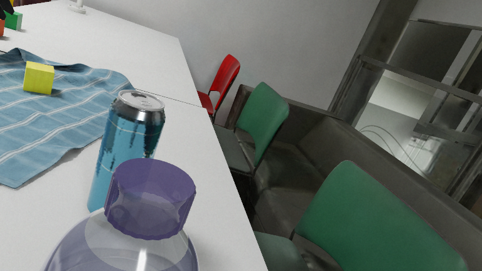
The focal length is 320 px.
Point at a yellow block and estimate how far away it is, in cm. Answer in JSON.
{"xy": [41, 78], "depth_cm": 67.2}
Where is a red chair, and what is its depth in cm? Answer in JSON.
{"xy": [230, 73], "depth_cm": 214.4}
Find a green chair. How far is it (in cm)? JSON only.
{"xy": [265, 109], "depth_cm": 158.2}
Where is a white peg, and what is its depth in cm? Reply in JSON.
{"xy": [76, 9], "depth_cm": 177.1}
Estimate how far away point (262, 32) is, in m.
2.566
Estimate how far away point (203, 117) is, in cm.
93.5
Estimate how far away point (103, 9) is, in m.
2.244
